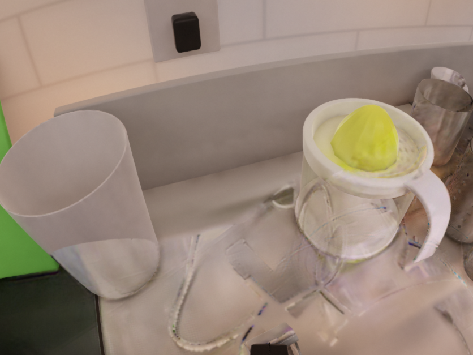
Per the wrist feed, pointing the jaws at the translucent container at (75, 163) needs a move up.
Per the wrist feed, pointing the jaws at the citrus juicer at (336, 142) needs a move up.
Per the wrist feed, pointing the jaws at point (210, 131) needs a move up.
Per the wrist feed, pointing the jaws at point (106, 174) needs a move up.
